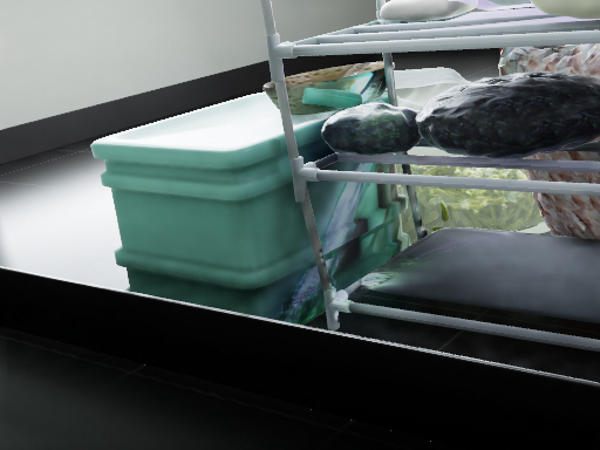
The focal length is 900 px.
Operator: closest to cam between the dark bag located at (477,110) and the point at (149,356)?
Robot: dark bag located at (477,110)
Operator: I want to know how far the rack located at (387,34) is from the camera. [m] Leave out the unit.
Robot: 1.11
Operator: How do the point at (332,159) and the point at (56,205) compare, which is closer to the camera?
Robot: point at (332,159)
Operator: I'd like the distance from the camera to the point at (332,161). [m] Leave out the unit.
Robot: 1.21
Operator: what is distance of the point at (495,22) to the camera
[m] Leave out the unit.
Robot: 1.12
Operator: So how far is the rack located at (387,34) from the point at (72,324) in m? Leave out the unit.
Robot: 0.58
